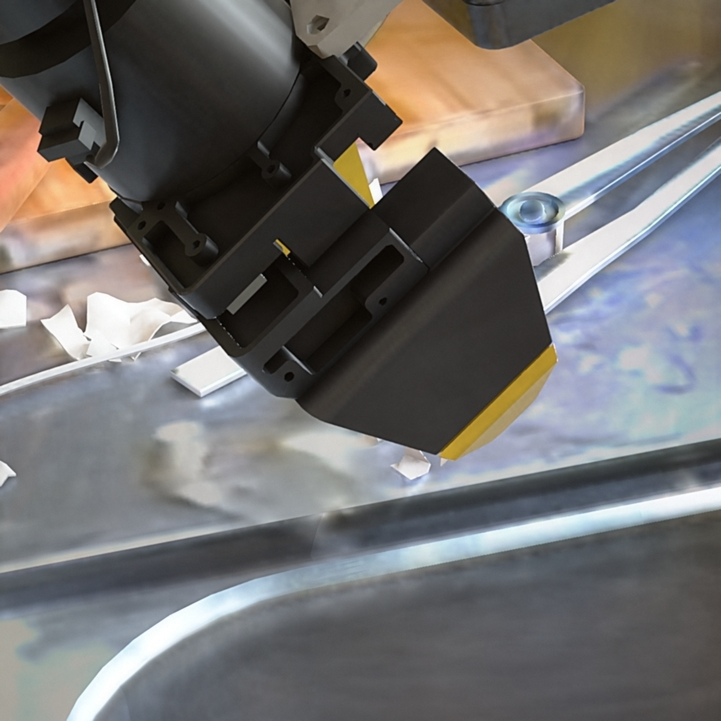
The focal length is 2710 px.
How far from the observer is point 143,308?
79.2 cm

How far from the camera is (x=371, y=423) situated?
588 mm

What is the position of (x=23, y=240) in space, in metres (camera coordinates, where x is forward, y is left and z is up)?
(0.808, 0.100, 0.036)

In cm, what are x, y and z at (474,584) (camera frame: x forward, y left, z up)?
(70.3, -3.0, -5.8)

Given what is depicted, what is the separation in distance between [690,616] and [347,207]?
0.670ft

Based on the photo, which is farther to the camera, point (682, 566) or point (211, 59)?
point (682, 566)

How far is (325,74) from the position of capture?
0.590 meters

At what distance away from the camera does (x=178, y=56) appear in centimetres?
56.7

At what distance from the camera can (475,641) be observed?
0.711 meters

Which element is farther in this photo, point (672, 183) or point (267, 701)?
point (672, 183)

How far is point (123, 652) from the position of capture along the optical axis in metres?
0.666

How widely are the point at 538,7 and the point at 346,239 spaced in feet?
0.229

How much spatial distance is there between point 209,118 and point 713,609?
0.230 metres

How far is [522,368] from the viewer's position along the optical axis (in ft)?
1.969

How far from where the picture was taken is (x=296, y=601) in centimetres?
68.9

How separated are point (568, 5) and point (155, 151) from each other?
0.099 m

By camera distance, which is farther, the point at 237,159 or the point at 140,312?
the point at 140,312
